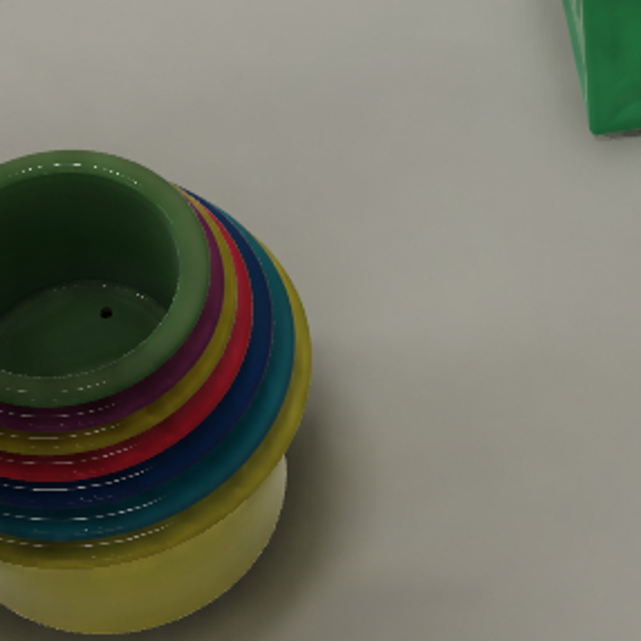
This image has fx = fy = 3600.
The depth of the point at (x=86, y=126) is 30 inches.
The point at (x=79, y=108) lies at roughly 30 inches from the camera.
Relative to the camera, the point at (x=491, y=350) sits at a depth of 28 inches.
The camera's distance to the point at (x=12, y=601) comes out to 27 inches.
